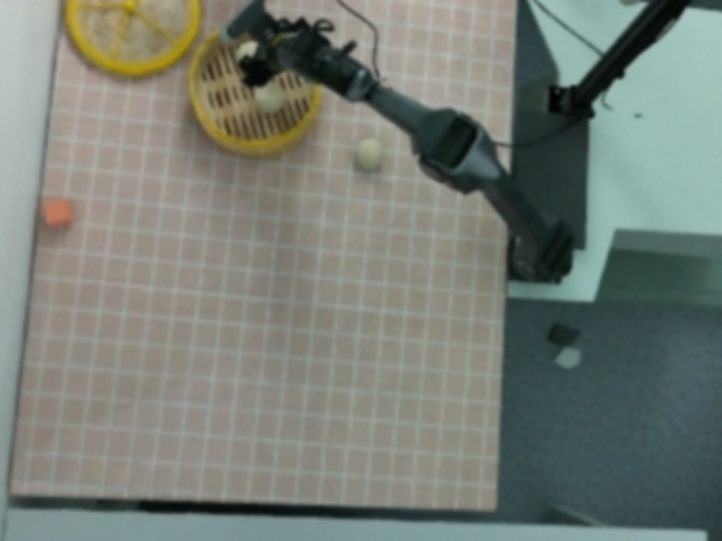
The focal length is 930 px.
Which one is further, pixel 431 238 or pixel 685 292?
pixel 685 292

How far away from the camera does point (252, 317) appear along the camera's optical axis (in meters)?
1.607

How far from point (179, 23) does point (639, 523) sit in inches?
64.86

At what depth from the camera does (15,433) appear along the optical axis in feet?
5.217

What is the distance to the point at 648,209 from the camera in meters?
1.702

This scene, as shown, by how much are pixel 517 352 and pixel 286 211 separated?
0.972 m

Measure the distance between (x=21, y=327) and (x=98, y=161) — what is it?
1.000 feet

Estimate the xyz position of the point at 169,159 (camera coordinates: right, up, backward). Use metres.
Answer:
(-0.326, 0.191, -1.633)

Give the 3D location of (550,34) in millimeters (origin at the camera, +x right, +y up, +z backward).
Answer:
(357, 445, -1734)

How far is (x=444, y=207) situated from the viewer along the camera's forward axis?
1.654 m

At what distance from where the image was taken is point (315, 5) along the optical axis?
1688 millimetres

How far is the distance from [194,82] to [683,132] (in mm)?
903

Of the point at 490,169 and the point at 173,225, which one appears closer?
the point at 490,169

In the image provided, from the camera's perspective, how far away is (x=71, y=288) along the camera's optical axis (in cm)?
159.5

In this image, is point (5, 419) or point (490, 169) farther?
point (5, 419)

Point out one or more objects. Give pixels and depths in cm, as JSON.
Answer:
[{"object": "woven steamer lid", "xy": [142, 1], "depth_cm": 163.5}, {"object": "steamer basket", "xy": [198, 65], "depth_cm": 163.2}]

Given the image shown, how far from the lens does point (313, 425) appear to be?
158.9 centimetres

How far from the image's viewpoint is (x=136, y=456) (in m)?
1.565
